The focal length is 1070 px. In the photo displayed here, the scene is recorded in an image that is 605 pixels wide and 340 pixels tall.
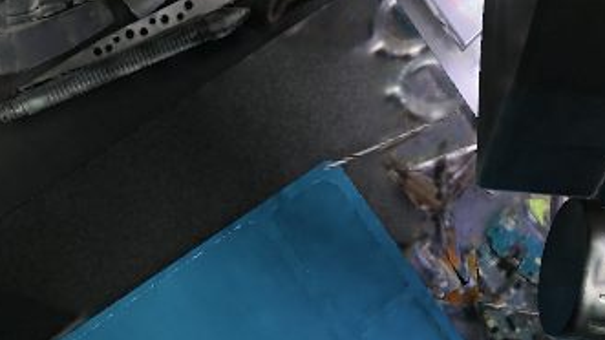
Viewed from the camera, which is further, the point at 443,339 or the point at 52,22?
the point at 52,22

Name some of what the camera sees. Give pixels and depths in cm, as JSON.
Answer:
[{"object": "grey ribbed tool handle", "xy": [200, 30], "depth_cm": 47.6}]

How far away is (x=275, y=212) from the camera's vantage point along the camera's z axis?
0.459m

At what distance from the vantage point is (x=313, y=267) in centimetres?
45.6

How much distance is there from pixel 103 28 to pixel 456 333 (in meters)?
0.208

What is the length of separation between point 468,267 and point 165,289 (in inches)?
5.05

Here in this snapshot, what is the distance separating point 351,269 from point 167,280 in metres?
0.078

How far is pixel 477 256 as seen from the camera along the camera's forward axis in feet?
1.490

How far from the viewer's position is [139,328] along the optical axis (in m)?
0.453

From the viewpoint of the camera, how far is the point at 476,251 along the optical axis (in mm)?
455

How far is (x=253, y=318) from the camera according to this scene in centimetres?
45.3

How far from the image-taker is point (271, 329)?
1.485ft

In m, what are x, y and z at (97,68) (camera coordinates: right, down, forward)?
(-0.091, -0.045, 0.475)

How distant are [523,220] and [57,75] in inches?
8.53

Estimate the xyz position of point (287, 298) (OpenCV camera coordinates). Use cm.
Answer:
(-0.6, 5.4, 45.4)

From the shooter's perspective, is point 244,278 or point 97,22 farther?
point 97,22

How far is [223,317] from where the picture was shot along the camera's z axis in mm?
453
